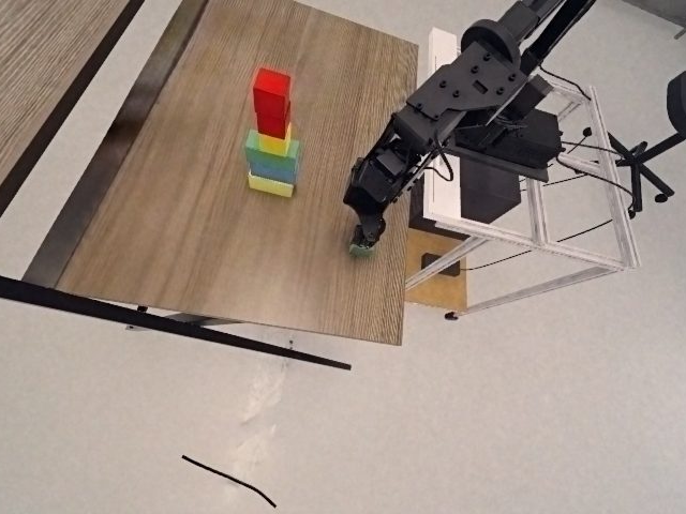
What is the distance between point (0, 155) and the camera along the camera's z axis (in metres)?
0.251

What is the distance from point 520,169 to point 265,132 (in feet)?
1.641

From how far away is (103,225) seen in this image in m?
0.370

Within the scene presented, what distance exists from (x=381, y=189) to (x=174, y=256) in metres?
0.278

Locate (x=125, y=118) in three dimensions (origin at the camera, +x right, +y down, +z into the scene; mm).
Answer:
(-304, -195, 421)

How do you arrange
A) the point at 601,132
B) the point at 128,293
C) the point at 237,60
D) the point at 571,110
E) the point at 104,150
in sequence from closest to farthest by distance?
1. the point at 128,293
2. the point at 104,150
3. the point at 237,60
4. the point at 601,132
5. the point at 571,110

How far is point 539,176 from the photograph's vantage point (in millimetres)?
577

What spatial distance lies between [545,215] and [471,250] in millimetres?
145

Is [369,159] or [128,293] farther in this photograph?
[128,293]

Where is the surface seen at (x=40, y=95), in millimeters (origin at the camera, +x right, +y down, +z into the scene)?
(-276, -147, 276)

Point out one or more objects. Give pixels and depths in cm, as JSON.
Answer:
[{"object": "blue block", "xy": [274, 176], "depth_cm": 39.8}, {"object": "yellow block", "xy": [265, 139], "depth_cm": 33.4}]

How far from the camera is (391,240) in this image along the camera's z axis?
0.450 meters

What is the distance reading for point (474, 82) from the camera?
0.695 ft

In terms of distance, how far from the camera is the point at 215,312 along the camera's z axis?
1.191ft

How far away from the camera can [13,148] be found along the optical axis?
25.5 cm

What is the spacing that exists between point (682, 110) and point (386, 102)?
5.447 ft

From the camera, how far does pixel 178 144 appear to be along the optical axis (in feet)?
1.410
